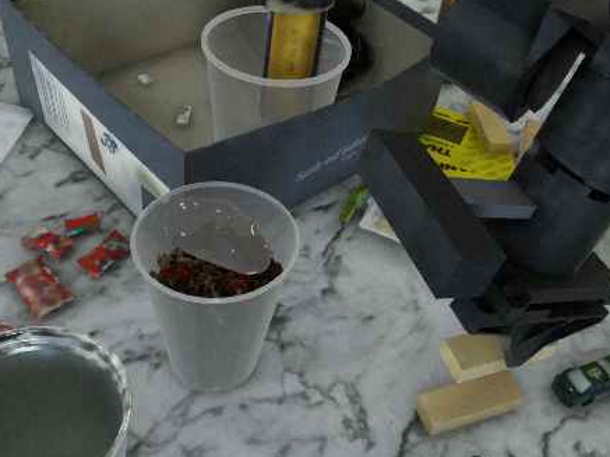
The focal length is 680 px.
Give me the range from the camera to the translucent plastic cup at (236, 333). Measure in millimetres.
414 mm
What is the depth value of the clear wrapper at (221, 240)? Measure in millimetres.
425 mm
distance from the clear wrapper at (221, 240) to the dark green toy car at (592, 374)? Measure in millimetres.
287 mm
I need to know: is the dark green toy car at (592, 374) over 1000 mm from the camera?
no
